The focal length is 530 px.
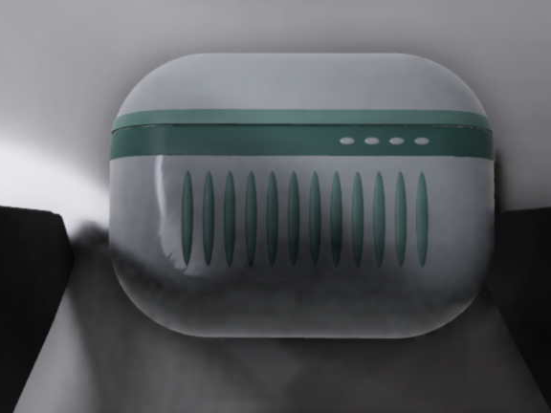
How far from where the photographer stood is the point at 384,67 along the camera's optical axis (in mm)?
78

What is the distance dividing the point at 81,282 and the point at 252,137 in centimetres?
4.5

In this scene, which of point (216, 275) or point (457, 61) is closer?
point (216, 275)

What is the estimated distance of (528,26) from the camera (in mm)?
96

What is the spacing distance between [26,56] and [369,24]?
0.203ft

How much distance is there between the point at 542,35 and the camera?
0.096 metres

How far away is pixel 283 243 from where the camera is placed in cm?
7.5

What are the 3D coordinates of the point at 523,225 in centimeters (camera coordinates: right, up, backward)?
(3.7, -0.3, -8.1)

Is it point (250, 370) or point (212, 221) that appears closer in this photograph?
point (212, 221)

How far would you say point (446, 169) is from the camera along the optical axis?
2.99 inches

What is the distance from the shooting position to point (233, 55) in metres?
0.081

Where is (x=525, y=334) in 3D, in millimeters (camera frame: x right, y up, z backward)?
(37, -19, -81)

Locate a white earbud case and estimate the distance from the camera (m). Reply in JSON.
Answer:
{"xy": [270, 151], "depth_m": 0.075}

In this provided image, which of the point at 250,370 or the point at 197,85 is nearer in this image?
the point at 197,85

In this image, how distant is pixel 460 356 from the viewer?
0.097 m

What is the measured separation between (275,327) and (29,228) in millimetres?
38

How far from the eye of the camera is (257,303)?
75 mm
